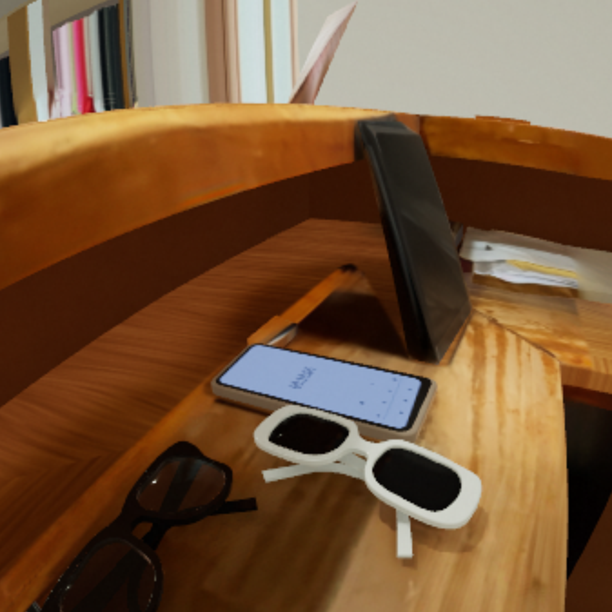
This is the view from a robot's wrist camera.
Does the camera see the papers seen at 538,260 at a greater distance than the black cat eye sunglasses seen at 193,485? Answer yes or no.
Yes
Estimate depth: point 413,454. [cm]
27.9
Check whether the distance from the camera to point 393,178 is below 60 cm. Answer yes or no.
Yes
